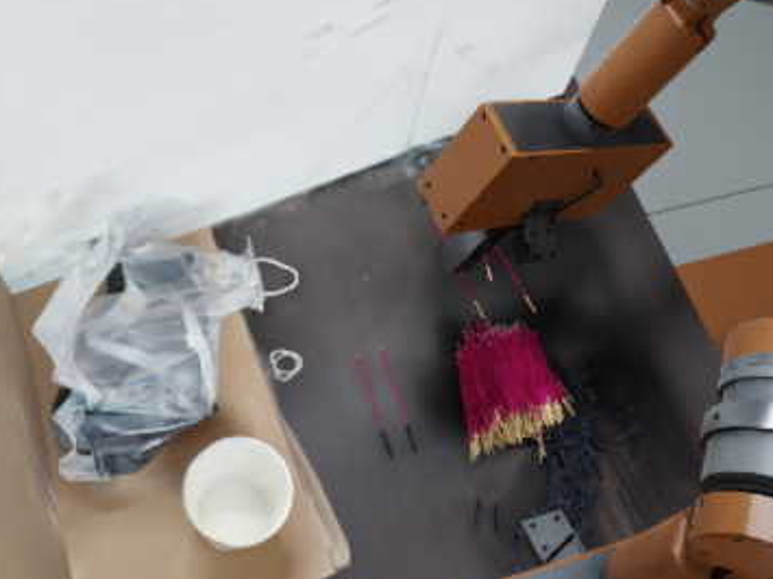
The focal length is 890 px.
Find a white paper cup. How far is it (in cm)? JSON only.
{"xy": [255, 493], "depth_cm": 69.2}
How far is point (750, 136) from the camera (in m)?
1.849
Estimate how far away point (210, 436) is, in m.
0.714
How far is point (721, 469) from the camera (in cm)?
33.1
